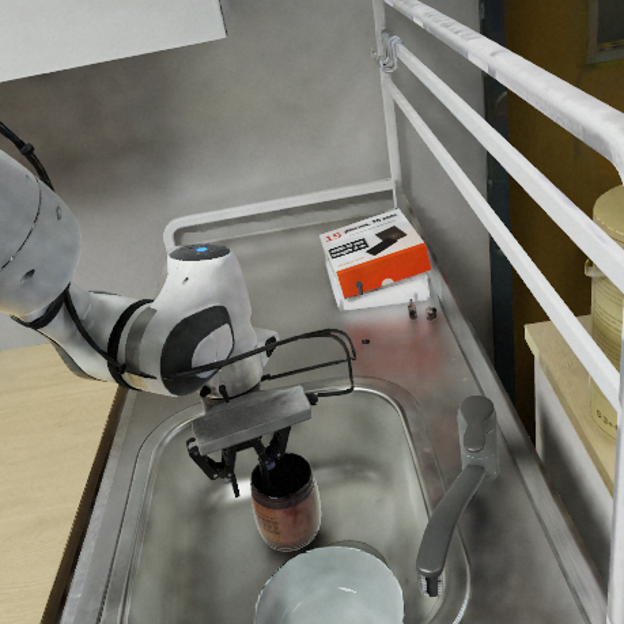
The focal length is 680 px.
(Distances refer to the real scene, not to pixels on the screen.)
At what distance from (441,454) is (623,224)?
0.356 m

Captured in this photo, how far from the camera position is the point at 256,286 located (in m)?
1.341

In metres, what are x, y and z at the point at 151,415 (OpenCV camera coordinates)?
(-0.242, 0.155, 1.037)

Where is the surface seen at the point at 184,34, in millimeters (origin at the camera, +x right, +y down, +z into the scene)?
(-206, -447, 1079)

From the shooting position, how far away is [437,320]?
1.133m

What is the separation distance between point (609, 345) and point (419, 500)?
0.962 ft

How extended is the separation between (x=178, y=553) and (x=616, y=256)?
74.1 cm

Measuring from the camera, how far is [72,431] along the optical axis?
3.371 feet

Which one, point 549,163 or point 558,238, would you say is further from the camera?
point 558,238

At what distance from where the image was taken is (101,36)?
3.507 ft

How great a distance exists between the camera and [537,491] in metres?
0.758

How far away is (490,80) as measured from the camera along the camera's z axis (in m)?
1.456

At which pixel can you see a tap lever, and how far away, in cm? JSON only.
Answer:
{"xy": [471, 409], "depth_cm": 76.7}

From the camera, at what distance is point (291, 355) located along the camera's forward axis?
3.654 feet

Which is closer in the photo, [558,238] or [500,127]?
[500,127]

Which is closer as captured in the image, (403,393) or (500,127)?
(403,393)

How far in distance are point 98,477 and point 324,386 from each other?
1.130 ft

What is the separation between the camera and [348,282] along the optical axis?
1.169 metres

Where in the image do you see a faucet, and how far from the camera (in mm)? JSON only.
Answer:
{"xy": [454, 496], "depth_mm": 677}
